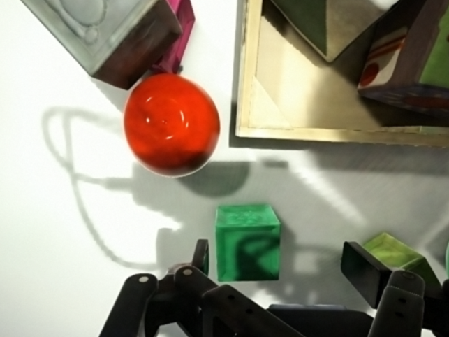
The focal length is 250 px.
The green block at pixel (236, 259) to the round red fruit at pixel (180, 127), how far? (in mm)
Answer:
around 120 mm
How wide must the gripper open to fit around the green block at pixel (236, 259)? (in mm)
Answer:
around 54 mm
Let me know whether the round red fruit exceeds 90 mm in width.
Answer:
no
